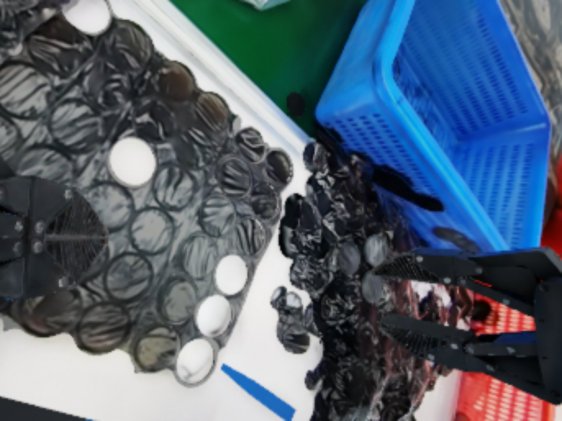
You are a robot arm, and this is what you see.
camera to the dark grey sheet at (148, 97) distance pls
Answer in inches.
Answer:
10.2
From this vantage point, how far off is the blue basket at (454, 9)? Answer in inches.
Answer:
20.1
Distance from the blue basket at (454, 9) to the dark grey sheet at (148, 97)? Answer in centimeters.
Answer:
44.7
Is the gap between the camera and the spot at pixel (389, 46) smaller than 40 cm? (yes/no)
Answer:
yes
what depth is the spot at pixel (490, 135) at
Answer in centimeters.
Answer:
66.0
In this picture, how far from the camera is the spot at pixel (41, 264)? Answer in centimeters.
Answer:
11.1
